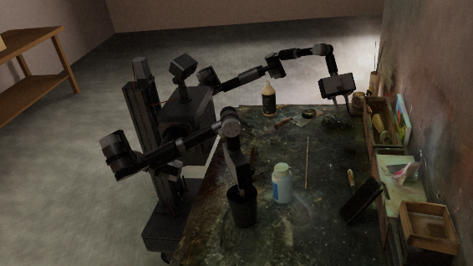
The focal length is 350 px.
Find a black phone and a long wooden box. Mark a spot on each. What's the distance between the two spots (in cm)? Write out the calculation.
Black phone: pixel (348, 211), depth ≈ 118.6 cm
Long wooden box: pixel (387, 109), depth ≈ 155.8 cm
Gap across the image ≈ 49.0 cm
Depth gap = 155.8 − 118.6 = 37.2 cm
Straight-line distance = √(gap across the image² + depth gap²) = √(49.0² + 37.2²) = 61.5 cm
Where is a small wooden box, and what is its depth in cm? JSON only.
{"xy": [421, 219], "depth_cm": 91.2}
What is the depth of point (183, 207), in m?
2.093
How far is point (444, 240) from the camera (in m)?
0.813
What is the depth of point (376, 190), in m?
1.116
